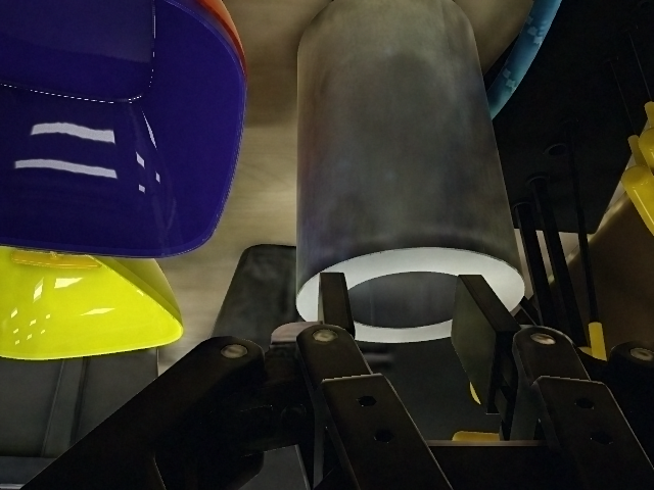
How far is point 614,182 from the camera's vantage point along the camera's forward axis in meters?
0.383

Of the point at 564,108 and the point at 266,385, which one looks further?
the point at 564,108

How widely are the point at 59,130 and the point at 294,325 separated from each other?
268 mm

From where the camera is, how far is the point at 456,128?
255 mm

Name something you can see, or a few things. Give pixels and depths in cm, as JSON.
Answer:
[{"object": "hex key", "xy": [646, 140], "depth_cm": 22.9}, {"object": "blue tube", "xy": [541, 13], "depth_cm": 28.9}]

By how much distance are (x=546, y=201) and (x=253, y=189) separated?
0.210 meters

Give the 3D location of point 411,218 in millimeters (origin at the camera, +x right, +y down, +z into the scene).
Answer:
(32, -10, 228)

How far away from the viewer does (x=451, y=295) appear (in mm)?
288

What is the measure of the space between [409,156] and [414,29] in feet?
0.252

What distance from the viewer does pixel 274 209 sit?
0.477m

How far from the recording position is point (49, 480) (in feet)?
0.265

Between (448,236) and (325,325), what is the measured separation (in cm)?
11.0

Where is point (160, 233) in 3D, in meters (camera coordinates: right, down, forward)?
(-0.099, -0.007, 0.353)

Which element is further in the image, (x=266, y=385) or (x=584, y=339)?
(x=584, y=339)

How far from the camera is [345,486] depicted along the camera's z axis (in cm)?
8.5

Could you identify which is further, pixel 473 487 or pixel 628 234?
pixel 628 234

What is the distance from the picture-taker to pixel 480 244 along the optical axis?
0.228 metres

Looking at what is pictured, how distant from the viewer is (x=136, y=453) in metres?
0.086
